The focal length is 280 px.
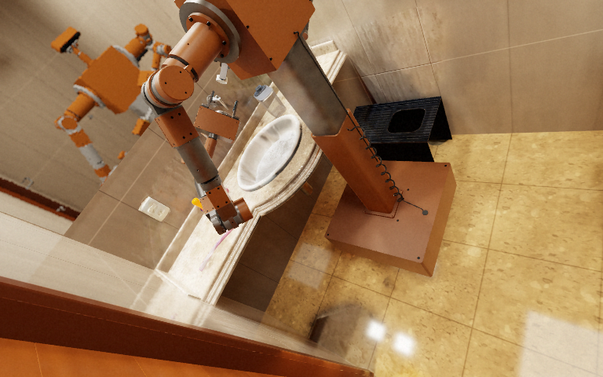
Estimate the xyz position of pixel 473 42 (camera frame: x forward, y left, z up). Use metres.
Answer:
(1.286, -0.793, 0.673)

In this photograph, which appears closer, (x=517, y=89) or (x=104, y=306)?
(x=104, y=306)

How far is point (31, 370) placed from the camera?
0.354 metres

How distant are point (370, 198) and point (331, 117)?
542mm

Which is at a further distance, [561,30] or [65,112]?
[561,30]

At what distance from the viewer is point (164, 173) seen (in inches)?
51.48

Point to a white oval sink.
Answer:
(261, 142)

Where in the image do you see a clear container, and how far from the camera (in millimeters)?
(272, 107), 1529 millimeters

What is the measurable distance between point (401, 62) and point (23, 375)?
1.750 metres

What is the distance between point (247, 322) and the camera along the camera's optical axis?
115.1 centimetres

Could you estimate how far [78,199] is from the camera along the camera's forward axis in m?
1.077

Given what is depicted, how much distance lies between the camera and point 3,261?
520 mm

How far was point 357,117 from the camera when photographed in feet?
6.148

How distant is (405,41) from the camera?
141.7 centimetres

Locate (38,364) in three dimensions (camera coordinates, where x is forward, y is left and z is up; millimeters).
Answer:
(370, 350, -235)

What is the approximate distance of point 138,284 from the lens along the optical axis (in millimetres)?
865

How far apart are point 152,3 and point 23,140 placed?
747mm

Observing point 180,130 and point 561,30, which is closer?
point 180,130

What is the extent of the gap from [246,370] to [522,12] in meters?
1.607
